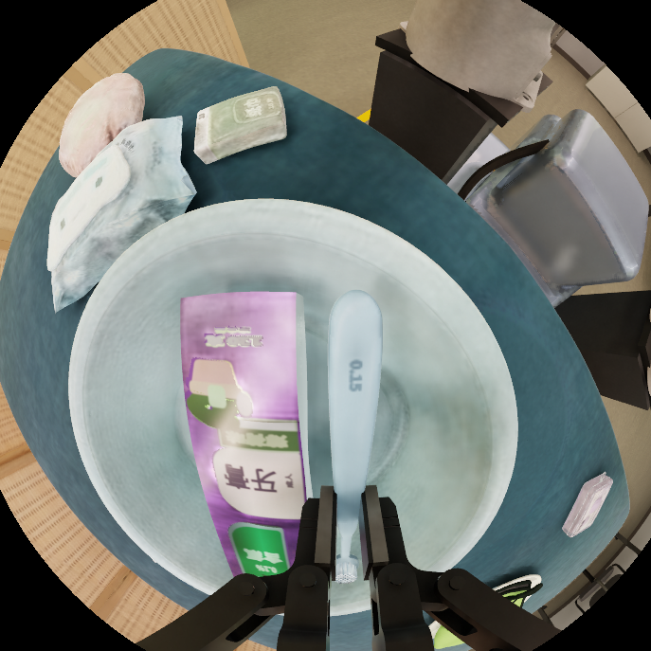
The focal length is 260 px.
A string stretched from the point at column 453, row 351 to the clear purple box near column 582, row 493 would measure 35.0 centimetres.
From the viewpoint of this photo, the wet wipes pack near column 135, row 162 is 13.5 centimetres away.
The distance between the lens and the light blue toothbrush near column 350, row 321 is 6.6 centimetres.
